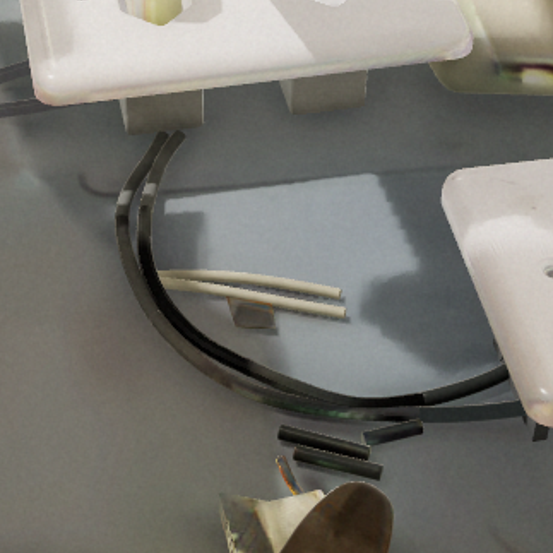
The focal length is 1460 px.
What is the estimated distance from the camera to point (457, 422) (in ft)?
1.104

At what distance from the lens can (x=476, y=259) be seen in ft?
1.068

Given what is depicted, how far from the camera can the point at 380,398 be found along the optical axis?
0.338m

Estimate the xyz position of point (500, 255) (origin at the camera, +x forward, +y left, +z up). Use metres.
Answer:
(0.324, -0.050, 0.005)

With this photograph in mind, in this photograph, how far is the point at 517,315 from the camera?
0.311 metres

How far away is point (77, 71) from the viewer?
1.216 feet

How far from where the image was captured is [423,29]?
15.18 inches

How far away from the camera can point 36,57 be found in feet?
1.233

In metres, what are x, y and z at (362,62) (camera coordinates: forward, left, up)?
(0.383, -0.023, 0.056)

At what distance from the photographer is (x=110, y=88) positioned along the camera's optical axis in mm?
372

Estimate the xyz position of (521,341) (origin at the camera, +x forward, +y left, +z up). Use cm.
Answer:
(30.6, -5.1, -1.4)

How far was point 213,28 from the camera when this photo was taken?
384 mm
